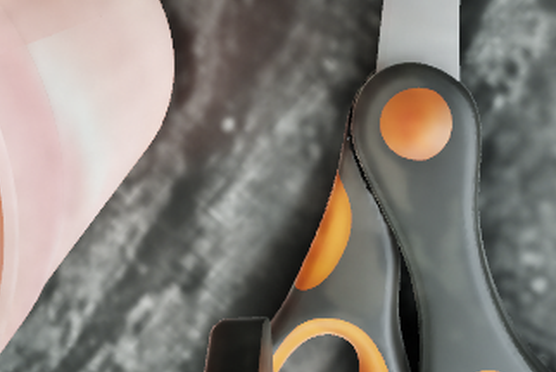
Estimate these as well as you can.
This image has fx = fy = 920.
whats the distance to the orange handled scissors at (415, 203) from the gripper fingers It's 44mm.
